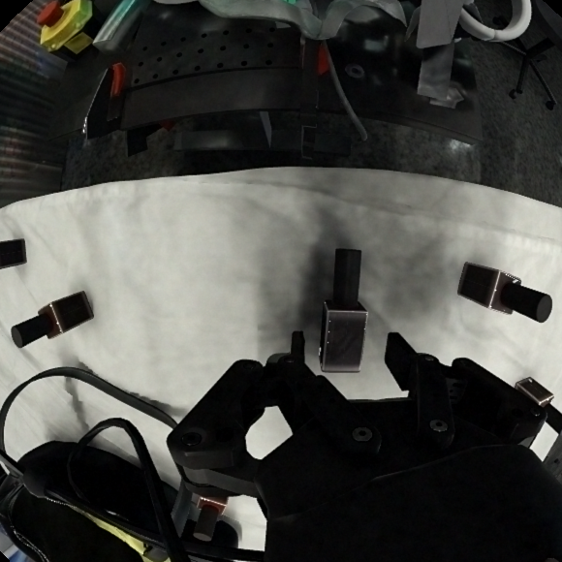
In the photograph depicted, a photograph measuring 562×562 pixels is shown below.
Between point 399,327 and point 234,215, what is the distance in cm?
14.7

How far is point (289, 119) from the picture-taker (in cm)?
88.2

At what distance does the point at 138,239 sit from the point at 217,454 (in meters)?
0.172

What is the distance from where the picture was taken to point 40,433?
25.1cm

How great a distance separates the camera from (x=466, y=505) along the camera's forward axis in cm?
2.1

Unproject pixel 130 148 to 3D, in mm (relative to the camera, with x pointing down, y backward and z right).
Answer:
(-167, -270, -189)

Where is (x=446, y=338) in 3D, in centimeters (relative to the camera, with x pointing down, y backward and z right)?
(4.6, -18.6, 13.5)

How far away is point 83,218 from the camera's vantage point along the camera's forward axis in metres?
0.174

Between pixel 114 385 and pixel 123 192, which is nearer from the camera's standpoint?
pixel 123 192

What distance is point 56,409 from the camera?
23.4cm

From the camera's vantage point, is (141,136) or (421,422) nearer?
(421,422)

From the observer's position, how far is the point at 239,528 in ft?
0.826

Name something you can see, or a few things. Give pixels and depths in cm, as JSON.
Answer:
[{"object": "nail polish bottle", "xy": [338, 357], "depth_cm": 16.3}]

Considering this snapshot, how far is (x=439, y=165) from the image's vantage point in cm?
88.2

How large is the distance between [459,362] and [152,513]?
302 mm

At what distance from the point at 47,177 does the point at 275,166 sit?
106.4cm

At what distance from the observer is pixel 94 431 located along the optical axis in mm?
117

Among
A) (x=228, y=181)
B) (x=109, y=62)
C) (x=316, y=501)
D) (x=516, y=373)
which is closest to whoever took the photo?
(x=316, y=501)
